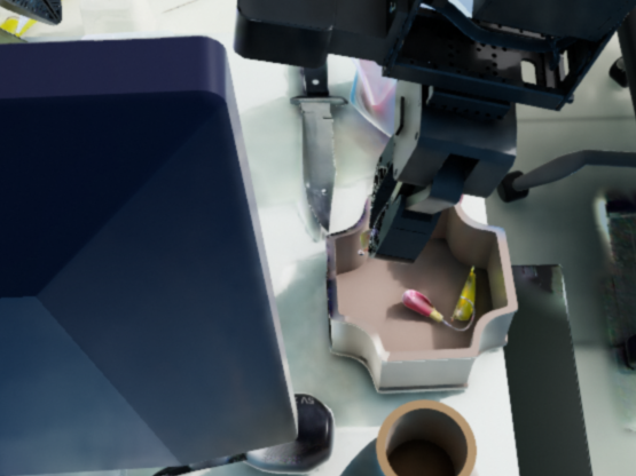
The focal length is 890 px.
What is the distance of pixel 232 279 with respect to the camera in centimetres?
29.7

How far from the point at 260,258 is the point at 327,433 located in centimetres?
32.5

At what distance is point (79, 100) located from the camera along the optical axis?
8.21 inches

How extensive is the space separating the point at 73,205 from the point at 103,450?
0.771 feet

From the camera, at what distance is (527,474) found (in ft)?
3.098

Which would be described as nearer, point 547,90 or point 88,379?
point 88,379

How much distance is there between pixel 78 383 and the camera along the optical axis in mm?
330

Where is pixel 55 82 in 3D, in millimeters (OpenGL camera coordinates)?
(-61, 36, -210)

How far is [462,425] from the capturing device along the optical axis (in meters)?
0.390

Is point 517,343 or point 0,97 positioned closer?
point 0,97

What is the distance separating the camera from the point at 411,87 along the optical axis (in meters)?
0.483

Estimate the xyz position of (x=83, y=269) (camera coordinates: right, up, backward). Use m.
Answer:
(-0.065, -0.009, -0.250)

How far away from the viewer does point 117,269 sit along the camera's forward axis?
0.847 ft

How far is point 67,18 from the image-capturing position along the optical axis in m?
0.972

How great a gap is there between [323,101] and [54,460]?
1.356ft

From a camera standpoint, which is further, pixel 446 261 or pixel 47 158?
pixel 446 261

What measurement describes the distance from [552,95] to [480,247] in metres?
0.230
